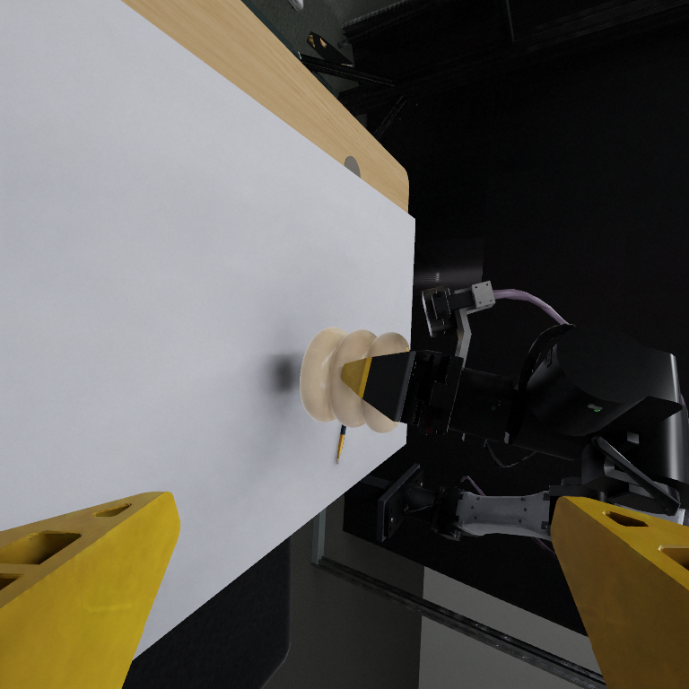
Where does pixel column 529, row 432 sit, left or right, with respect to the gripper?
right

Estimate the left/right move needed to align the gripper with pixel column 666, row 372.
18.5 centimetres to the right

Pixel column 148, row 56: lateral and vertical shift needed to align the TCP?
16.5 centimetres to the left / 16.8 centimetres up

How far must you still advance to be level with pixel column 529, row 432?
about 17.8 centimetres

